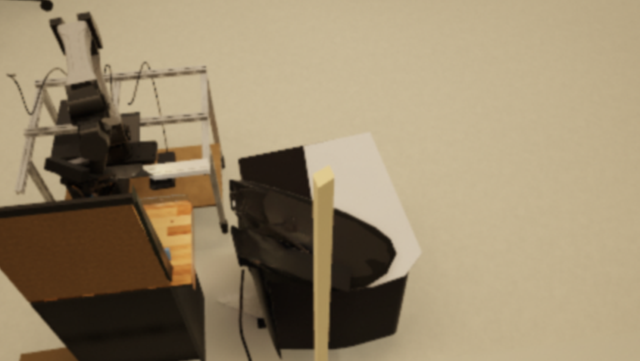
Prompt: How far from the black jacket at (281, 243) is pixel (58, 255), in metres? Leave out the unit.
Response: 0.52

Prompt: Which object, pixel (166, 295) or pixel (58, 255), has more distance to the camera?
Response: pixel (166, 295)

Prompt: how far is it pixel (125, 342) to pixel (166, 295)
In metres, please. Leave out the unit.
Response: 0.30

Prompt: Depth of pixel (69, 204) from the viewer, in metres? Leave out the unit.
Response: 1.16

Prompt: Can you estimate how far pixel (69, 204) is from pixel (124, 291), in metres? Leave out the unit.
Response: 0.38

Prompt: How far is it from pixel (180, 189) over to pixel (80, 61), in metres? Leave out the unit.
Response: 0.85

